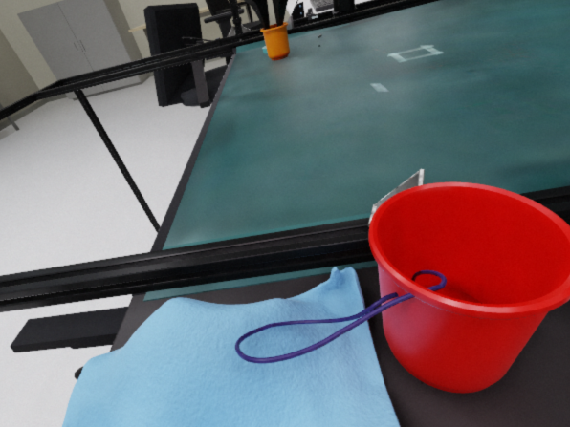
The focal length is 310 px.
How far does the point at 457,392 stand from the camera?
0.443 ft

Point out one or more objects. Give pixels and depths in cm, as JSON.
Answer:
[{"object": "red cup", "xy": [524, 252], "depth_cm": 12.4}, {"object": "orange cup", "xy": [274, 44], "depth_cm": 63.6}, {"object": "violet cord", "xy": [364, 316], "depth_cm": 10.0}]

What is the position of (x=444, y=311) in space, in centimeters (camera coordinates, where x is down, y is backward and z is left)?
(3.0, -9.9, -4.9)

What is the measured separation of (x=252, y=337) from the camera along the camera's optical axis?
13.4 centimetres

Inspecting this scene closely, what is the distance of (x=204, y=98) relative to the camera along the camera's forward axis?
1611 millimetres

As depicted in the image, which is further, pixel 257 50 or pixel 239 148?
pixel 257 50

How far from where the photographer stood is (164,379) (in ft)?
0.42

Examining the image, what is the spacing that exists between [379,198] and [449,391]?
0.14 m

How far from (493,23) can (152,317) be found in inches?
27.55

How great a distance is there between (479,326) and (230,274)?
138mm

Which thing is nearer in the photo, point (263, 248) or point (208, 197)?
point (263, 248)

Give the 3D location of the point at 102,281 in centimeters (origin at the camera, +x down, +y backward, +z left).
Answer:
(4.5, -19.9, 12.2)

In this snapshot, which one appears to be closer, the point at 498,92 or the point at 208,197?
the point at 208,197

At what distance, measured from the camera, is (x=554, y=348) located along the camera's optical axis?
0.14 meters

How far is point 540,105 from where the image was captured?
30.2cm

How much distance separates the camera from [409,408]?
0.441 feet

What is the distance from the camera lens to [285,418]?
0.13m

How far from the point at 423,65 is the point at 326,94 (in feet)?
0.49
